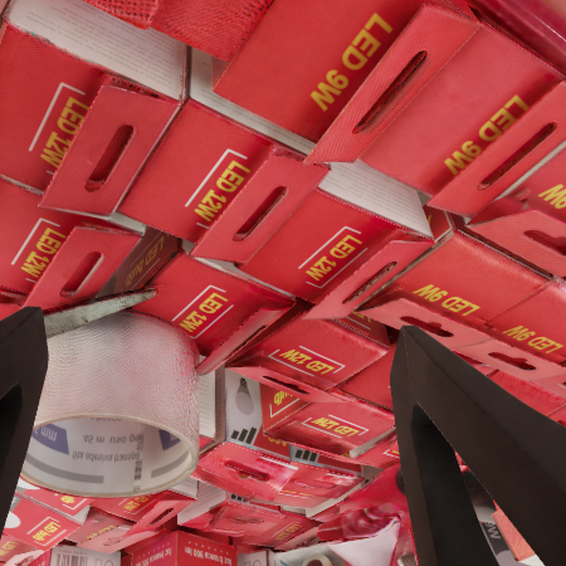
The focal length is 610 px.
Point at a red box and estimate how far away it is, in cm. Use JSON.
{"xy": [433, 152], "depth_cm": 20.7}
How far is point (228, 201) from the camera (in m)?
0.22
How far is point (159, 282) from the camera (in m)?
0.25
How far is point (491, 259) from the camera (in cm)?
24.6
